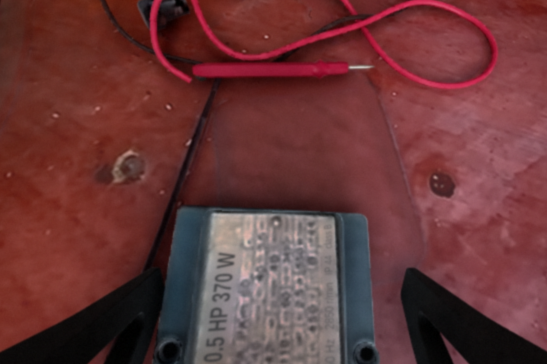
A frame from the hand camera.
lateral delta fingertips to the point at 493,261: right 9.2 cm
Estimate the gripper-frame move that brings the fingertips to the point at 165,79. left 6.4 cm; up 6.1 cm; forward 7.9 cm
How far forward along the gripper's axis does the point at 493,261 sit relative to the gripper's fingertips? 1.9 cm
